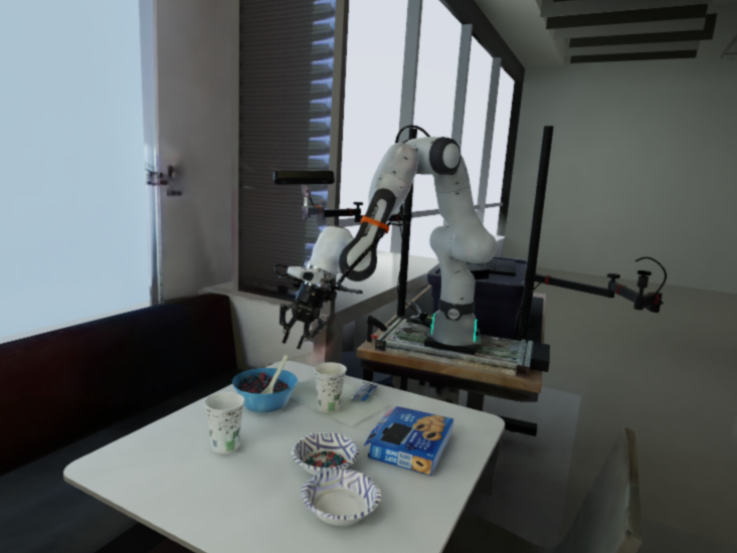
What's the depth of the blue bowl seen at (251,401) in this frame?
A. 90.5 inches B. 49.0 inches
=> B
How far into the scene is pixel (635,307), counting from the camera?
A. 46.8 inches B. 21.3 inches C. 9.7 inches
=> A
What is the distance between pixel (481,532) and the paper cup seen at (227,421), measured point to point?
A. 55.7 inches B. 30.5 inches C. 16.7 inches
=> B
please estimate depth for the empty patterned paper bowl seen at (336,501)
A. 36.8 inches B. 56.6 inches
=> A
